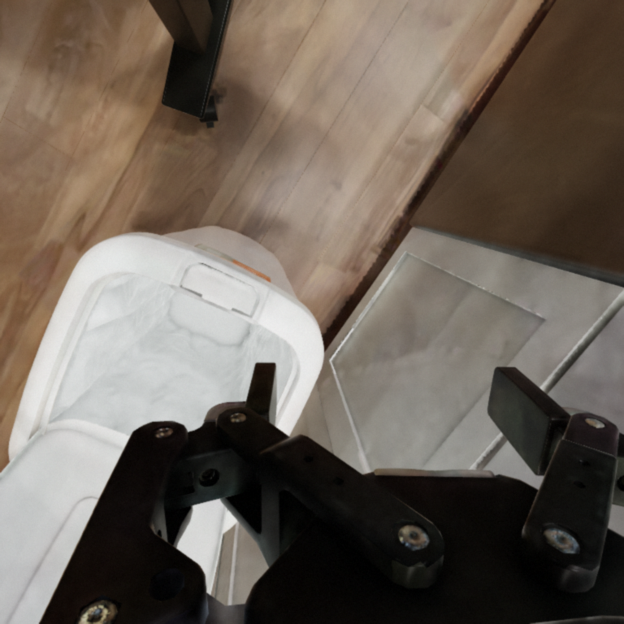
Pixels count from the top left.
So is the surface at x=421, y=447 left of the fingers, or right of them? The answer is right.
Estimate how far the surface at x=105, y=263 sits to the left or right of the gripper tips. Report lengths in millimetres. My estimate is 252mm left.
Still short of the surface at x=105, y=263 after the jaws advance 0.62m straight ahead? No.
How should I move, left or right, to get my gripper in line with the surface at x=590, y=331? right
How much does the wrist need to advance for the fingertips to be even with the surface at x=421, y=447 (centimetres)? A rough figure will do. I'd say 29cm.
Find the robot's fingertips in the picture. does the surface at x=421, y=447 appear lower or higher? The surface at x=421, y=447 is lower in the picture.
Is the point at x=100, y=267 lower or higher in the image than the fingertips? The point at x=100, y=267 is higher in the image.
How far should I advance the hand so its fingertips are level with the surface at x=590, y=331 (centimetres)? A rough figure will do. That'd be 20cm.
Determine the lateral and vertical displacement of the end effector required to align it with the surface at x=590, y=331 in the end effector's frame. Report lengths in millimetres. Move the gripper 241mm right and 56mm down.
